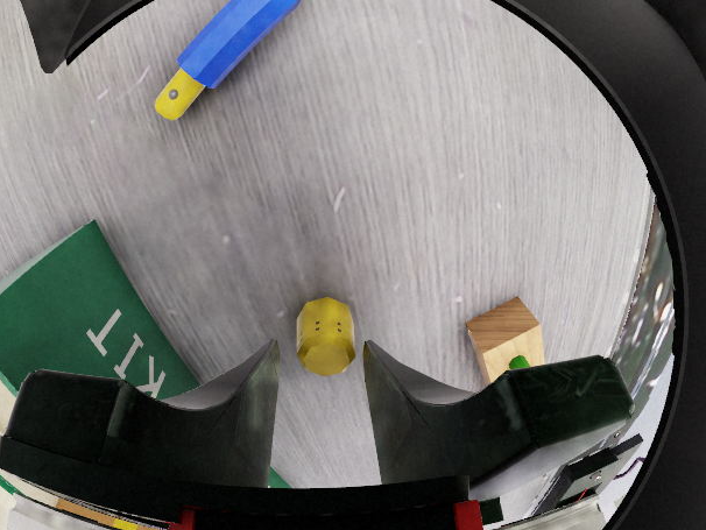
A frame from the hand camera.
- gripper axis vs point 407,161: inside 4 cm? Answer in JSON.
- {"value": false}
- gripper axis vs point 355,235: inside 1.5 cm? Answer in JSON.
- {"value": false}
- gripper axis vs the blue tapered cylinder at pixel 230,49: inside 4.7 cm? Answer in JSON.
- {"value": false}
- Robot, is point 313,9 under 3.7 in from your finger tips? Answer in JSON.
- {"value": false}
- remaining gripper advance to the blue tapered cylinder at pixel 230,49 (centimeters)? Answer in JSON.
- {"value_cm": 3.2}
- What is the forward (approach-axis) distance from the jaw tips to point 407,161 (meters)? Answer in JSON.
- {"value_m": 0.036}
